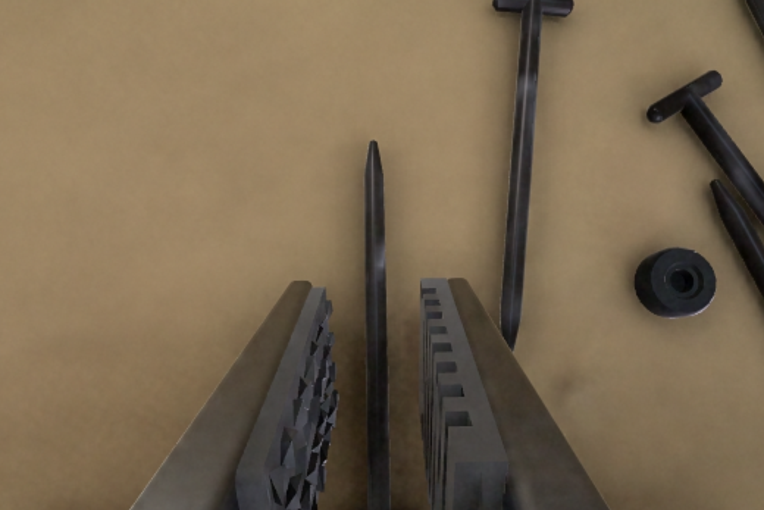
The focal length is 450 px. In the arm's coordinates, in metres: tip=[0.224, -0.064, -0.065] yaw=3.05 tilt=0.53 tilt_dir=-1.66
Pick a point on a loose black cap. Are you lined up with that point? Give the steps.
Loose black cap: pixel (675, 274)
Where the gripper would land: (383, 349)
Error right in the image ≈ 0.066 m
Error up in the image ≈ 0.015 m
Image right, in the arm's axes = (cos(yaw), sin(yaw)) = (cos(3.05), sin(3.05)) = (-0.996, 0.091)
Image up, in the arm's axes = (-sin(yaw), cos(yaw)) = (-0.091, -0.996)
Move = error right × image right + error up × image up = 0.066 × (-0.996, 0.091) + 0.015 × (-0.091, -0.996) = (-0.067, -0.009) m
New position = tip + move = (0.224, -0.064) + (-0.067, -0.009) = (0.157, -0.073) m
Distance to move = √((-0.067)² + (-0.009)²) = 0.068 m
Lined up (within 0.02 m)? 0.068 ≥ 0.02, so no
